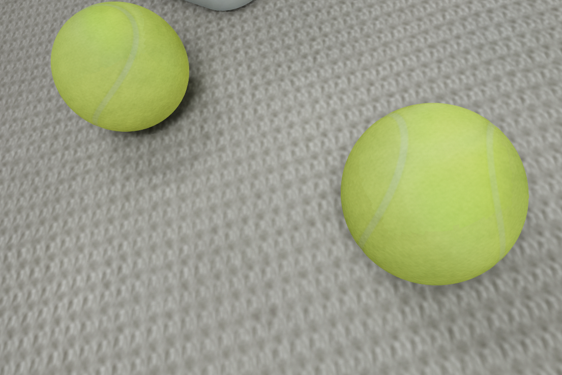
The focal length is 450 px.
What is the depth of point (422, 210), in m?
0.139
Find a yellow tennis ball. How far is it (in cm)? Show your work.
Position in the image: (134, 69)
Edge pixels: (74, 112), (165, 20)
Apparent size = sqrt((165 - 74)^2 + (112 - 20)^2) = 129 px
True size: about 6.4 cm
Depth = focal length * true size / apparent size = 450 * 6.4 / 129 = 22.3 cm
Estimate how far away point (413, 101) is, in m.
0.234
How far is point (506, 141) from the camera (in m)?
0.153
